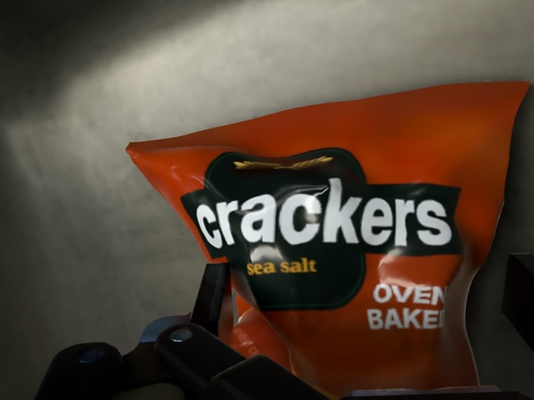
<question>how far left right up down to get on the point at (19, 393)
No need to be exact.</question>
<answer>Left: 0.15 metres; down: 0.08 metres</answer>
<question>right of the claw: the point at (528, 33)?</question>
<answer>Yes</answer>
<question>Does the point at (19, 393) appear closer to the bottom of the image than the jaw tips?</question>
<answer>Yes</answer>
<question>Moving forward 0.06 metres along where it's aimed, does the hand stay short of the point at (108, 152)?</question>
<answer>Yes</answer>
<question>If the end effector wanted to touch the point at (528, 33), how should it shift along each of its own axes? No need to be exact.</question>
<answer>Right: 0.05 metres; up: 0.07 metres; forward: 0.01 metres</answer>
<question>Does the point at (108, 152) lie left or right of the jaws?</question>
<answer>Left</answer>
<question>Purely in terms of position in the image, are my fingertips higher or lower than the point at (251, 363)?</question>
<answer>Higher</answer>
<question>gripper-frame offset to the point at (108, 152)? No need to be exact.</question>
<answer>Left: 0.10 metres; up: 0.02 metres; forward: 0.08 metres</answer>
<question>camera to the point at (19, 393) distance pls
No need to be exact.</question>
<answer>0.24 metres</answer>
